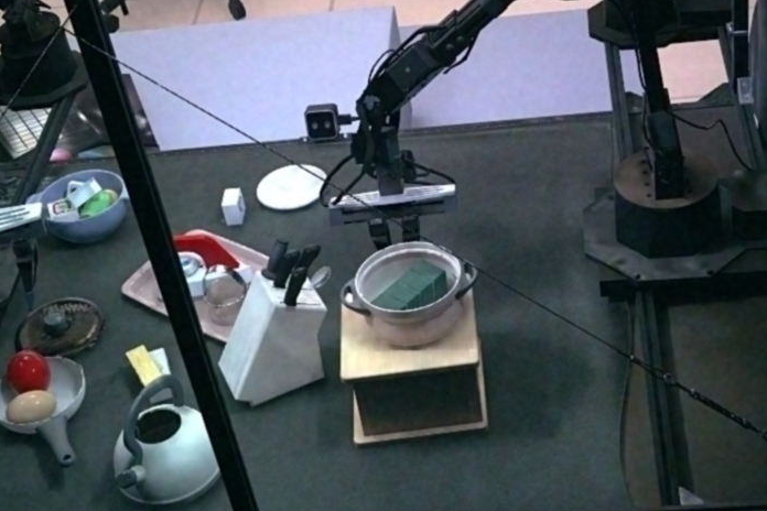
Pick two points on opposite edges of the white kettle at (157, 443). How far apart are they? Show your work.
True size ≈ 13.6 cm
Opposite edges: (140, 392), (178, 506)
Size in pixels = √((178 − 140)² + (506 − 392)²) = 120 px
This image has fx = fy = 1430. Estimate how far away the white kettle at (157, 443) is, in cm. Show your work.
Depth = focal length × true size / size in pixels = 1430 × 13.6 / 120 = 162.1 cm
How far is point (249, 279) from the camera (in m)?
1.830
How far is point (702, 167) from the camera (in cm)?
171.5
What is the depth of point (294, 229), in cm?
192.2
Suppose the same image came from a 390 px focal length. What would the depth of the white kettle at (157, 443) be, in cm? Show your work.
Depth = focal length × true size / size in pixels = 390 × 13.6 / 120 = 44.2 cm
